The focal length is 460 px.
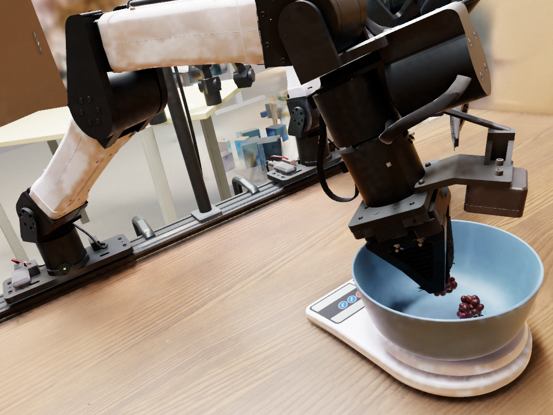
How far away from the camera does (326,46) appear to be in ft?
1.112

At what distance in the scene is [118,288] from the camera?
0.710 m

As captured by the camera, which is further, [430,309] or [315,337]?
[315,337]

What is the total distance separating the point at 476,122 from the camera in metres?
0.377

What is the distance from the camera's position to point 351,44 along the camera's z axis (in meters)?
0.404

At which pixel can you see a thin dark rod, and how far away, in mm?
(195, 147), 820 mm

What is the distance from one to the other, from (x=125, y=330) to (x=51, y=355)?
9.8 centimetres

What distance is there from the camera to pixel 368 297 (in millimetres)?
411

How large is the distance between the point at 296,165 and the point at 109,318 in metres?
0.464

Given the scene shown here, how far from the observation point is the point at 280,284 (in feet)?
2.097

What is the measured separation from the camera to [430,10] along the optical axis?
1.930 feet

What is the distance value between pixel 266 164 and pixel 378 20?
40.1 centimetres

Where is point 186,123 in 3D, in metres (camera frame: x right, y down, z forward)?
(-0.152, -0.142, 0.779)

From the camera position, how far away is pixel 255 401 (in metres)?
0.463

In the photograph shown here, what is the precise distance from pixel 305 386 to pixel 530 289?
0.232 m

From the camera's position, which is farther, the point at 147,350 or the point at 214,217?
the point at 214,217

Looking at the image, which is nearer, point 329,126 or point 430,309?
point 329,126

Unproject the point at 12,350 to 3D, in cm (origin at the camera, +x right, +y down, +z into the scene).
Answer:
(-36.1, 19.5, 61.7)
